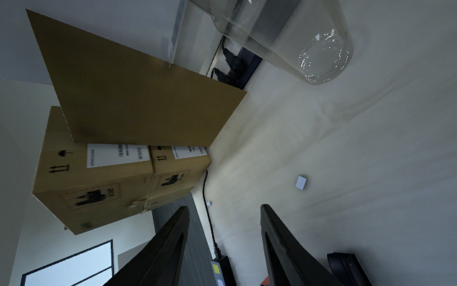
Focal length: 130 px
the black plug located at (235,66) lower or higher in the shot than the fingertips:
higher
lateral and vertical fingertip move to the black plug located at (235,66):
0.022m right, then 0.098m up
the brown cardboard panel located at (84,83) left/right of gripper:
left
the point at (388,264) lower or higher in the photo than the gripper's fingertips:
lower
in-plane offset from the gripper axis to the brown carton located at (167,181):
0.176m left, then 0.201m down
